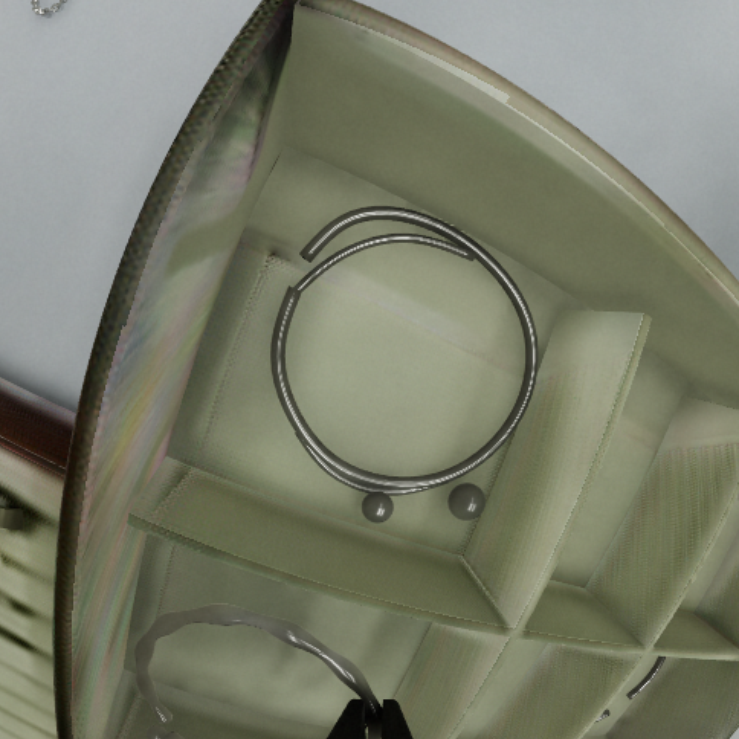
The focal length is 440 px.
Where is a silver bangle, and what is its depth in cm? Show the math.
Location: (359, 480)
Edges: (302, 248), (491, 454)
Size in the image = √((491 - 302)² + (454 - 248)²) = 280 px
True size ≈ 7.1 cm
Distance = focal length × true size / size in the image = 440 × 7.1 / 280 = 11.2 cm
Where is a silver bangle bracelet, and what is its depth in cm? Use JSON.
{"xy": [145, 654], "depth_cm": 8.1}
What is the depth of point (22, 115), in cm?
7.8
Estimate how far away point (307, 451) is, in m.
0.107
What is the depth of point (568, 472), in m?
0.093
